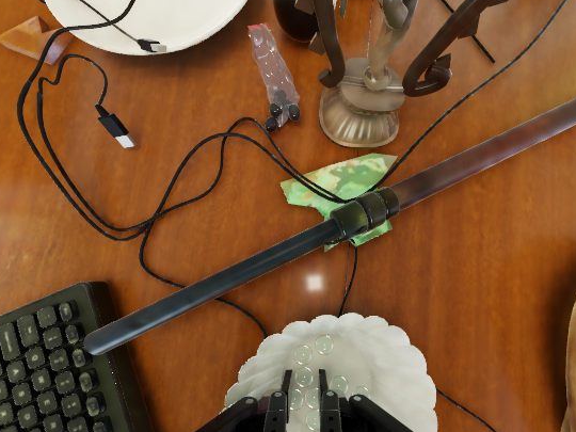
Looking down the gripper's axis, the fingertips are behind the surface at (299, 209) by 5 millimeters.
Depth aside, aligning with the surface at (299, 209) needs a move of 7 millimeters to the left and 163 millimeters up.
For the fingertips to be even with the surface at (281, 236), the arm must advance 6 millimeters.
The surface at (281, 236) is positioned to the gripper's left.
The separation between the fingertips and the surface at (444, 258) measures 179 millimeters.
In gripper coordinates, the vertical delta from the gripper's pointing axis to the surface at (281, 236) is 135 millimeters up.
